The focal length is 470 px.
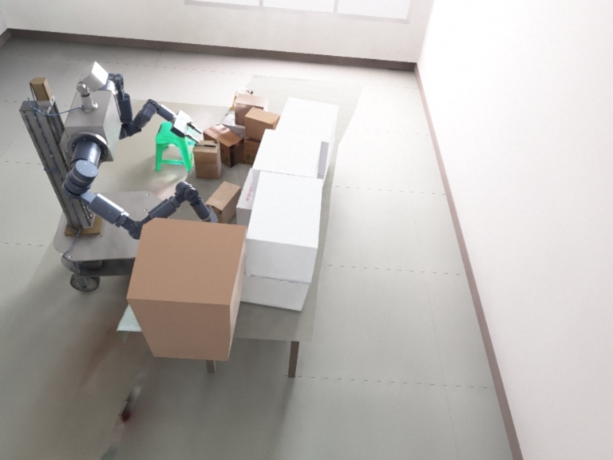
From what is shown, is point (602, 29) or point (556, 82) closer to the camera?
point (602, 29)

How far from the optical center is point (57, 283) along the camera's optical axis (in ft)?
9.46

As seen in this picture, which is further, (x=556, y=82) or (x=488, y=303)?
(x=488, y=303)

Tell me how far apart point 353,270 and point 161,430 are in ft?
4.91

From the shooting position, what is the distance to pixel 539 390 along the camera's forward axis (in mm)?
2200

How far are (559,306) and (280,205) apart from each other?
1326 millimetres

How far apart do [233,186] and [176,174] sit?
1184 mm

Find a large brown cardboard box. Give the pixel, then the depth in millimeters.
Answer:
[198,299], 1673 millimeters

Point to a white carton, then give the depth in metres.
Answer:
[284, 216], 2.055 metres

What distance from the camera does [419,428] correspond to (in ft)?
8.03

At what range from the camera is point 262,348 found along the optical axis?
8.829 ft

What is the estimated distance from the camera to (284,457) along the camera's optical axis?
230.3 cm

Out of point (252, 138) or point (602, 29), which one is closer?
point (602, 29)

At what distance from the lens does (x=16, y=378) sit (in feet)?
8.09

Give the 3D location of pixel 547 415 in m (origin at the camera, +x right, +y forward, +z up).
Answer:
(1.094, 2.121, -0.841)

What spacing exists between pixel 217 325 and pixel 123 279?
4.603ft

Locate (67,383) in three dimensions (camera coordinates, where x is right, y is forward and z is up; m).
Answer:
(-1.262, 2.470, -0.811)

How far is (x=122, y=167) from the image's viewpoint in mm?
3654

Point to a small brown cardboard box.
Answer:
(212,167)

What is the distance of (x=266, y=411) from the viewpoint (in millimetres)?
2448
